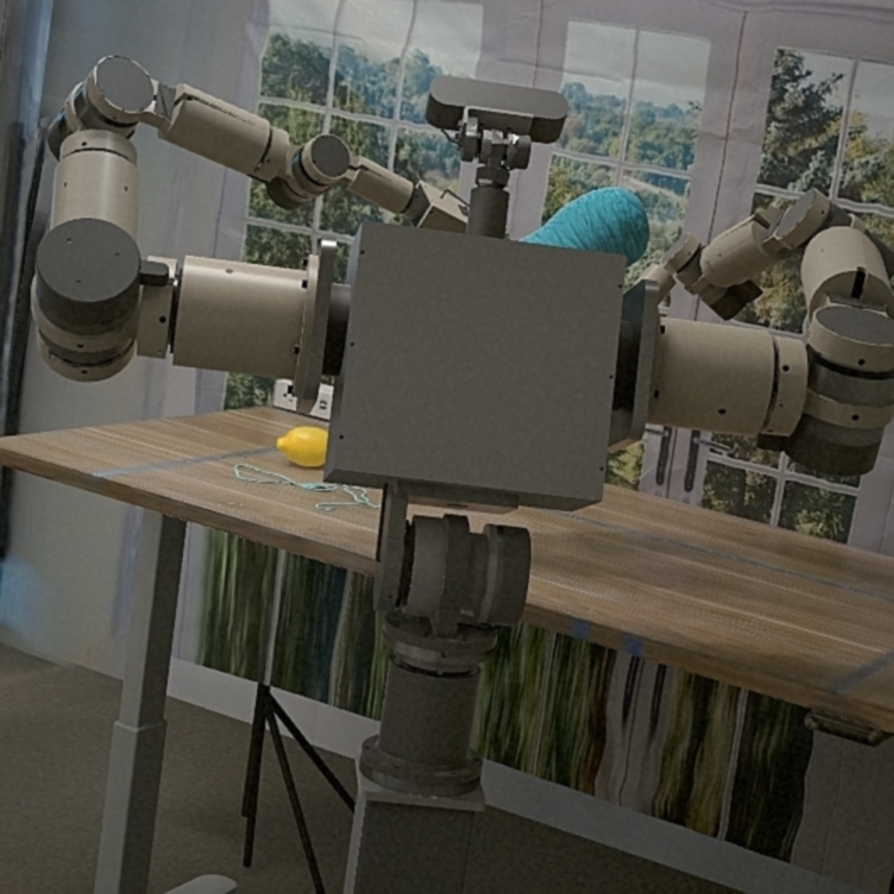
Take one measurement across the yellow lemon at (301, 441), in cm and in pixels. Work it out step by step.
Actual span ≈ 5.4 cm
Endpoints: (299, 464), (303, 427)
Apparent span = √((303 - 299)² + (464 - 427)²) = 37 px
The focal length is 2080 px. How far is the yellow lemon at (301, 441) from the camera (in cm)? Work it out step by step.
Depth = focal length · actual span / apparent span = 2080 · 5.4 / 37 = 303.6 cm
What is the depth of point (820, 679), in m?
2.295
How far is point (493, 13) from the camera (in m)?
3.209
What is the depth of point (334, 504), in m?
2.796
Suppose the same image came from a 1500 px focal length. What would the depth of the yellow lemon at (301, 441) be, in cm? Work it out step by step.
Depth = focal length · actual span / apparent span = 1500 · 5.4 / 37 = 218.9 cm
